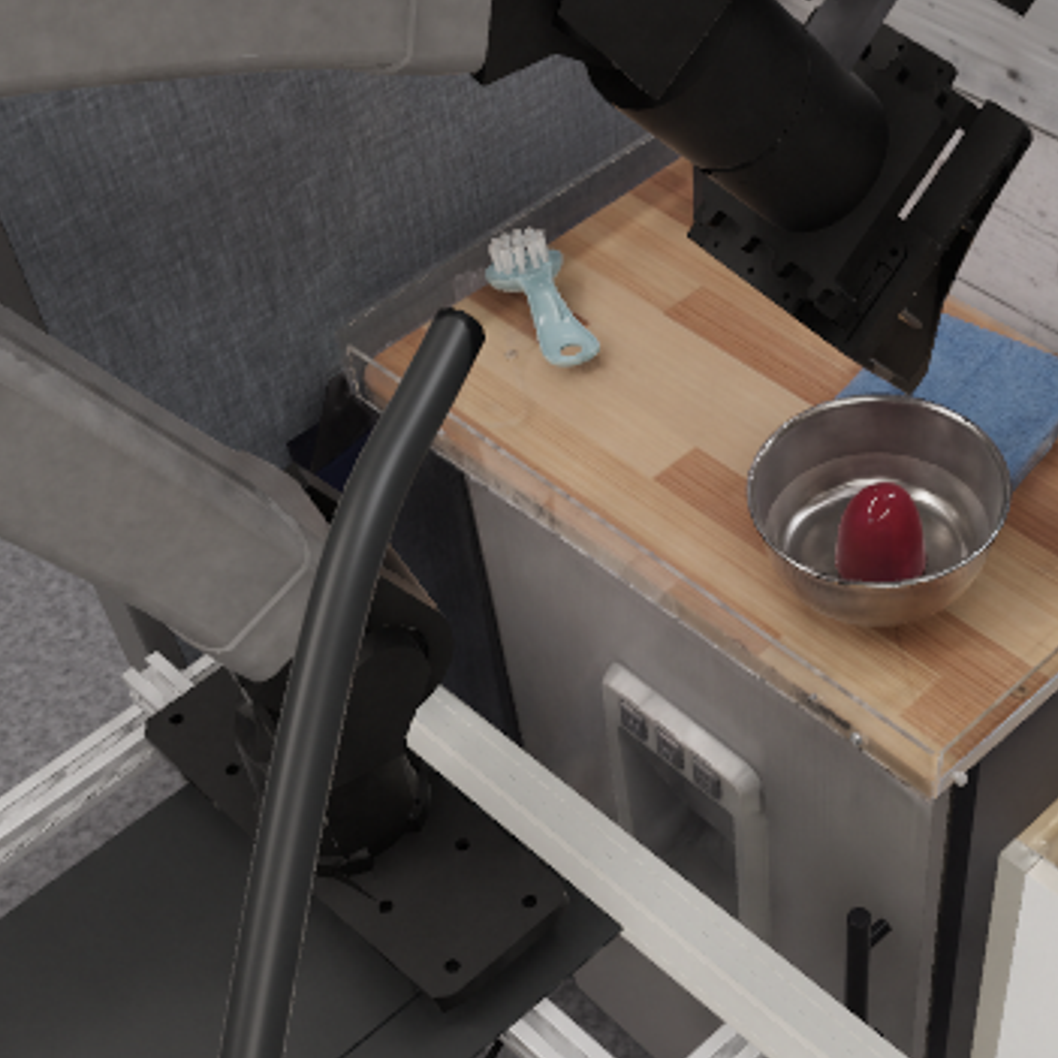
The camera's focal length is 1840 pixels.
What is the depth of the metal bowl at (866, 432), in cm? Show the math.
Real size: about 11.6 cm
Edges: (771, 560), (997, 447)
Size in the image = sqrt((997 - 771)^2 + (560 - 447)^2) = 253 px
Depth = focal length * real size / size in the image = 1840 * 11.6 / 253 = 84.4 cm
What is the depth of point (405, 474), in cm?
37.4
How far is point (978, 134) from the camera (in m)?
0.652
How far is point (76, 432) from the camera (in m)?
0.534
